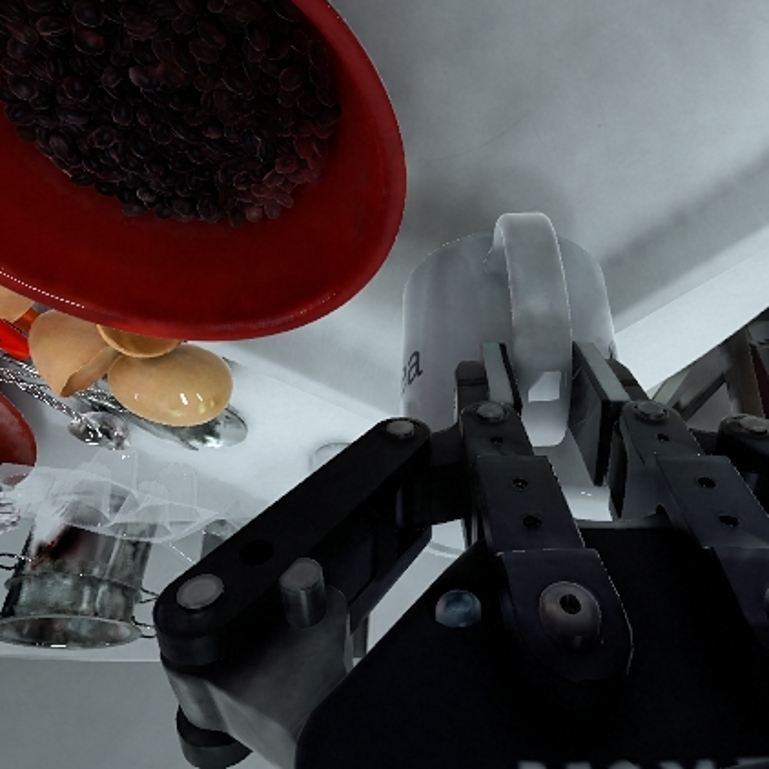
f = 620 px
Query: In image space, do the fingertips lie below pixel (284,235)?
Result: Yes
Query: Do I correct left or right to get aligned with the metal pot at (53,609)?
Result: Left
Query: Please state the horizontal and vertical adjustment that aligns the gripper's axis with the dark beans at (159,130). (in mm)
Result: Left by 123 mm, then up by 59 mm
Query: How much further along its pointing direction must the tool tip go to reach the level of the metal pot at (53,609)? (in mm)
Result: 182 mm
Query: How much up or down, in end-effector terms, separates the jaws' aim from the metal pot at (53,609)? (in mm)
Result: Down by 269 mm
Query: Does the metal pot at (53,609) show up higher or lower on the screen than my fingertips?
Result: Lower
